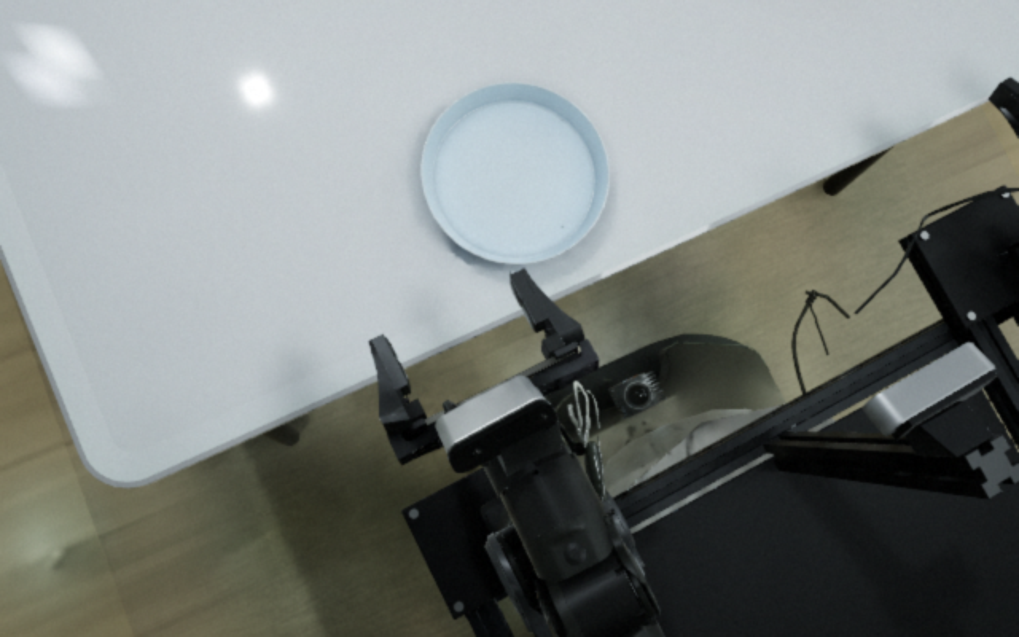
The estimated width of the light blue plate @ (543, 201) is 18 centimeters.
